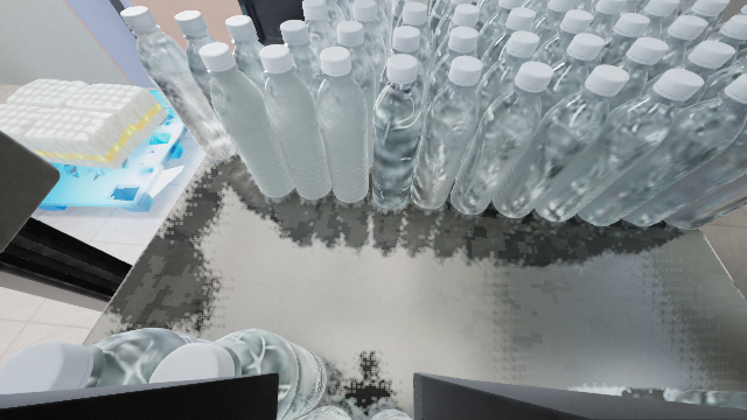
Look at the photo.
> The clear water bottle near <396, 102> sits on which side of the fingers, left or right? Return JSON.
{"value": "right"}
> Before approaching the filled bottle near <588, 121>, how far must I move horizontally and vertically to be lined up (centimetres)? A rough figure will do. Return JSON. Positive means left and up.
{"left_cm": -22, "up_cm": 17}
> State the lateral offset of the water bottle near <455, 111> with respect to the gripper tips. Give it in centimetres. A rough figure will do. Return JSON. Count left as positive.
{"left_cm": -9}
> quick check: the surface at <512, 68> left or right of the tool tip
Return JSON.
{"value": "right"}
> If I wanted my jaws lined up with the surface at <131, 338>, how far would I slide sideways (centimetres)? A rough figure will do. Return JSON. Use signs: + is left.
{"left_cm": 13}
